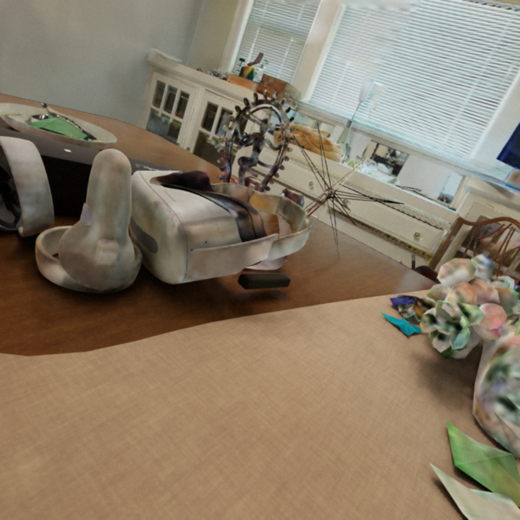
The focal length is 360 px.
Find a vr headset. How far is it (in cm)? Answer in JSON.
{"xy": [225, 224], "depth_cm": 34.8}
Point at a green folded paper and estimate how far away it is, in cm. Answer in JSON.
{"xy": [501, 471], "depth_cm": 28.5}
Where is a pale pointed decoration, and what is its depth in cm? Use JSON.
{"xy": [499, 510], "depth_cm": 24.2}
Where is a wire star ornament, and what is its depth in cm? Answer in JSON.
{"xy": [324, 201], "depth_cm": 68.1}
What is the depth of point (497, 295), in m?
0.40
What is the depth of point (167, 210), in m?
0.33
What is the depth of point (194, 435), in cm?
22.8
